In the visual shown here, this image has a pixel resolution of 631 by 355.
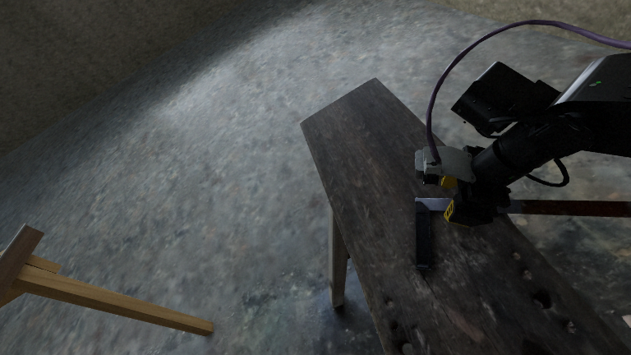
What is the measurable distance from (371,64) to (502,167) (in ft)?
6.215

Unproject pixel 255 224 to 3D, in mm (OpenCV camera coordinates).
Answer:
(-352, 279, 1456)

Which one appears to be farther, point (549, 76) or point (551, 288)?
point (549, 76)

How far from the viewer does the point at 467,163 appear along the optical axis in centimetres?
36.1

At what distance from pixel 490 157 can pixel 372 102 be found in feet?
1.348

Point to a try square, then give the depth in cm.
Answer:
[564,208], 38.4 cm

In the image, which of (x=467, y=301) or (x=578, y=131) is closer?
(x=578, y=131)

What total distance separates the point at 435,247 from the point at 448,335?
12.7 centimetres

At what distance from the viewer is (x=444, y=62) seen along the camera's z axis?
1.665m

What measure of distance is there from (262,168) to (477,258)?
1519 mm

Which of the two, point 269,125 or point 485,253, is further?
point 269,125

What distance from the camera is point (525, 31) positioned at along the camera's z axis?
1520 mm

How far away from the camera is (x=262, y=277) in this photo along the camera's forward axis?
1228 millimetres

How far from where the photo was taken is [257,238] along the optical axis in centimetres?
138.8

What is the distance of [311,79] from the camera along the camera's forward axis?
2.188 metres

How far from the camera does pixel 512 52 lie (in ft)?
4.818

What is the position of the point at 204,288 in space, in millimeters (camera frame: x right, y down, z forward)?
(-603, 598, 1335)

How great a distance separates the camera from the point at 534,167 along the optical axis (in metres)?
0.300
